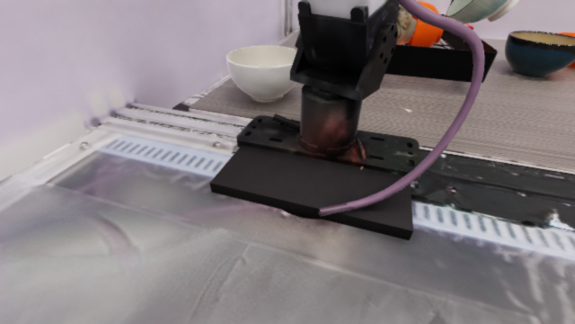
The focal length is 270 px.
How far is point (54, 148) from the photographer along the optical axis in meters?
0.330

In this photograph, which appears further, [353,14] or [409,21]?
[409,21]

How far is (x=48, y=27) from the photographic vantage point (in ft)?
0.989

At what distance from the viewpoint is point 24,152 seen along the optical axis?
0.302 m

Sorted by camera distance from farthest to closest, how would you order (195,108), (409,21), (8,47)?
1. (409,21)
2. (195,108)
3. (8,47)

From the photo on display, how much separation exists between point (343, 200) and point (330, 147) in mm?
64

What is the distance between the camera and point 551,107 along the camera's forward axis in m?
0.429

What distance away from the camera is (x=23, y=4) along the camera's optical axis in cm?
27.7

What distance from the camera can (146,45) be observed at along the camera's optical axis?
43.3cm

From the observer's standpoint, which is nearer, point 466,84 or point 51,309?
point 51,309

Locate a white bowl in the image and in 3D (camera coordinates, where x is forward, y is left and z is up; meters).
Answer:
(269, 85), at (0.387, 0.026, 0.108)

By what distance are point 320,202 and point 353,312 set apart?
8.8 centimetres

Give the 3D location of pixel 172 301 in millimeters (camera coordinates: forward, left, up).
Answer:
(178, 76, -91)

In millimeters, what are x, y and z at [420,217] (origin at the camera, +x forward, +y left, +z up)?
(238, -116, -48)

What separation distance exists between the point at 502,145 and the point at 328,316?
12.49 inches

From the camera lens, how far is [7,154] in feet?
0.942

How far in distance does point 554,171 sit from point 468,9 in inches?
10.34

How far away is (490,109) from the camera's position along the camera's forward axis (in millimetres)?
422
